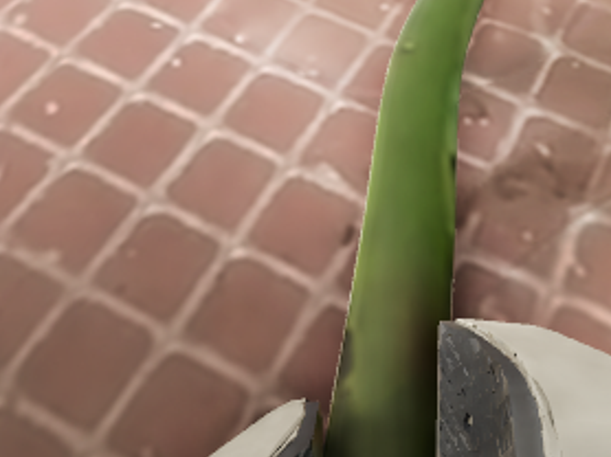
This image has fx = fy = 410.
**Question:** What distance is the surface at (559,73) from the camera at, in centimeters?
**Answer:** 10.1

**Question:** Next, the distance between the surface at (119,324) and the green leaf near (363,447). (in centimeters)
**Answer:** 5.6

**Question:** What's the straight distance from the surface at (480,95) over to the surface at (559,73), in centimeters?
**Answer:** 2.5

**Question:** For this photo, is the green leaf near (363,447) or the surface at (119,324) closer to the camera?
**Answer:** green leaf near (363,447)

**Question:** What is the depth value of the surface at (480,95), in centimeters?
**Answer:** 10.3

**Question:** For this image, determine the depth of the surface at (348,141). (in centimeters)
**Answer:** 10.4

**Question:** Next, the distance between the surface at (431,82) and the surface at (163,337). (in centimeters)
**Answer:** 8.6

